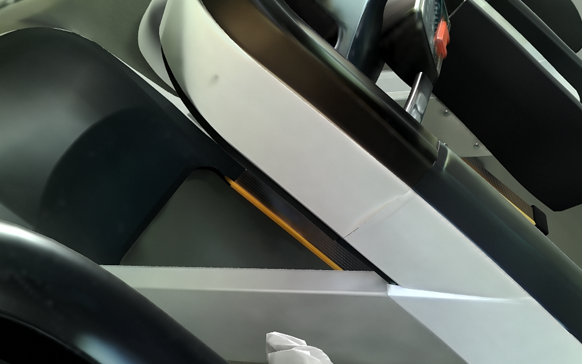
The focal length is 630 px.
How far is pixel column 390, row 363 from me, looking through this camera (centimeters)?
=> approx. 119.1 centimeters
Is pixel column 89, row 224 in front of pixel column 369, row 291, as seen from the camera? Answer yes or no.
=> no
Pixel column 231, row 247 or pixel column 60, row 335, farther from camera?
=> pixel column 231, row 247
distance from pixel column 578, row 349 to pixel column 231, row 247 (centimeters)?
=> approx. 105.8 centimeters
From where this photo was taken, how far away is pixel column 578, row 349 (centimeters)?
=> approx. 102.5 centimeters
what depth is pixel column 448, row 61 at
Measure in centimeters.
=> approx. 169.2 centimeters
